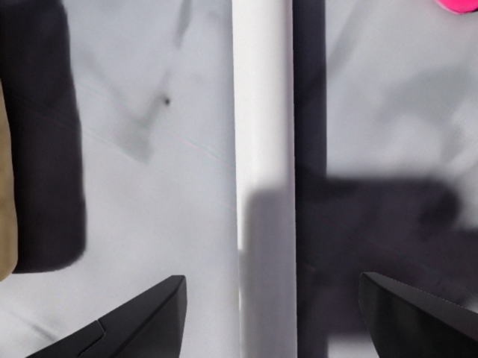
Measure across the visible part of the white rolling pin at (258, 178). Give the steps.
Real size ≈ 2.0 cm
Edge pixels: (236, 179), (294, 178)
Size in pixels = √((294 − 236)² + (179 − 178)²) = 58 px
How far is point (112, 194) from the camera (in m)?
0.133
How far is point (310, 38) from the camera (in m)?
0.130
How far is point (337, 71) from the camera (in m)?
0.131
